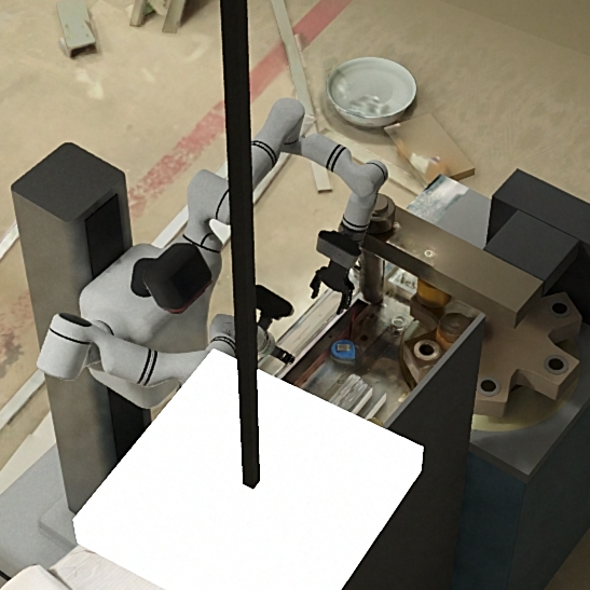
distance from the long thin strip located at <38, 379> to point <508, 586>? Tell me briefly.
Roughly 1.52 m in a straight line.

distance from the flat tan box located at <430, 154> to point <143, 195>? Tell me briefly.
Roughly 0.90 m in a straight line.

distance from point <174, 219> to point <162, 117>? Tell me briefly.
Roughly 0.47 m in a straight line.

distance from point <28, 368> to point <548, 353>? Tell me briefly.
Roughly 1.71 m in a straight line.

I need to know: is the long thin strip located at <38, 379> nearer the camera than point <162, 117> is?
Yes

Estimate depth: the flat tan box located at <430, 154>. Tell me briefly.
Depth: 5.25 m.

What's the additional depth of point <28, 368> compared with point <508, 586>? Tell me briefly.
0.84 m, approximately.

Does point <24, 246> fall at a range of less than 2 m from the camera?
No

